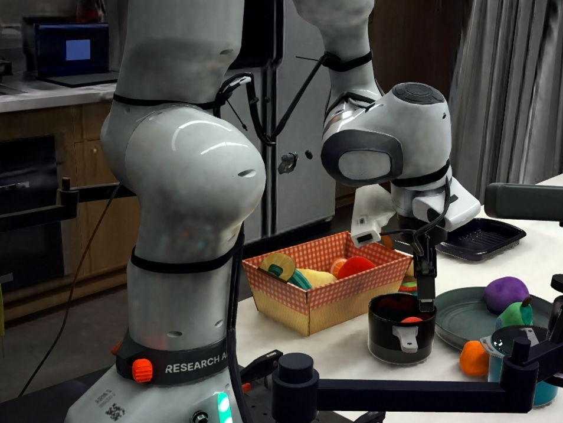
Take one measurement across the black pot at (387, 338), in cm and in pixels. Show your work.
True size ≈ 10.8 cm
Edge pixels: (368, 327), (434, 328)
Apparent size = √((434 − 368)² + (328 − 327)²) = 66 px
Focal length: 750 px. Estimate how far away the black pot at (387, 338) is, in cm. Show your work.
Distance = focal length × true size ÷ apparent size = 750 × 10.8 ÷ 66 = 122.7 cm
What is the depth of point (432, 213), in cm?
102.7
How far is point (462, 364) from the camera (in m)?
1.199
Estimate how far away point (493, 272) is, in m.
1.632
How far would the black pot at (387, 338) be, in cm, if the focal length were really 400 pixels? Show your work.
Distance = focal length × true size ÷ apparent size = 400 × 10.8 ÷ 66 = 65.5 cm
